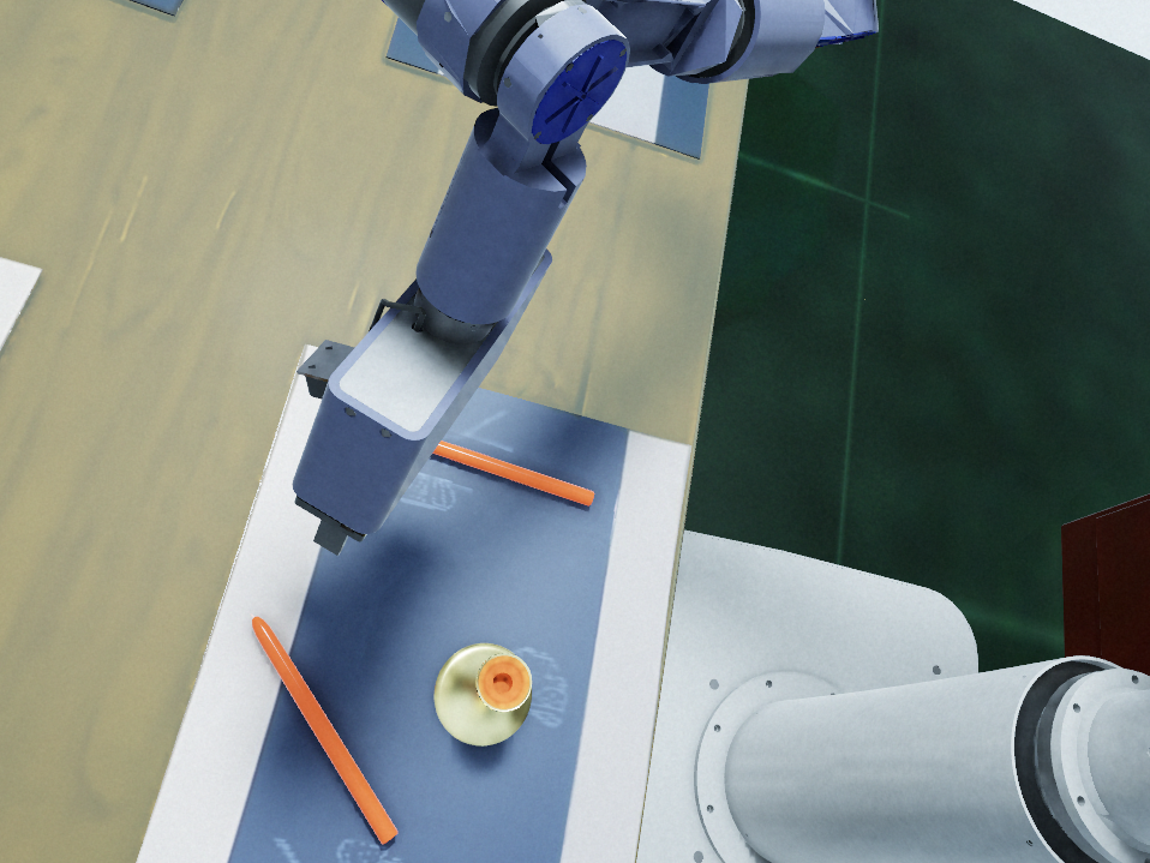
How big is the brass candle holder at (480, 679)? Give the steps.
Physical size ≈ 6.5 cm
Edges: (483, 643), (483, 745)
Size in pixels = 745 − 643 = 102 px
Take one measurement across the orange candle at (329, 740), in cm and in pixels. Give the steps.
Physical size ≈ 16.6 cm
Edges: (251, 613), (390, 838)
Size in pixels = √((390 − 251)² + (838 − 613)²) = 264 px
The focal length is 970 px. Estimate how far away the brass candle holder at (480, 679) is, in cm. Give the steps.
Distance from the camera = focal length × physical size / size in pixels = 970 × 6.5 / 102 = 61.8 cm
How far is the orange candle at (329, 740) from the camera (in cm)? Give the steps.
Distance from the camera = focal length × physical size / size in pixels = 970 × 16.6 / 264 = 61.0 cm
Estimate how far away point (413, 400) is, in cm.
41.0
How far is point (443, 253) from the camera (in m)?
0.399
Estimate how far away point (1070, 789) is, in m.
0.658
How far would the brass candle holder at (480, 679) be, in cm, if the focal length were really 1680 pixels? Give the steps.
Distance from the camera = focal length × physical size / size in pixels = 1680 × 6.5 / 102 = 107.1 cm
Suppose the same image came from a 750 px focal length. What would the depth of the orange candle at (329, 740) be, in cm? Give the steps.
Distance from the camera = focal length × physical size / size in pixels = 750 × 16.6 / 264 = 47.2 cm
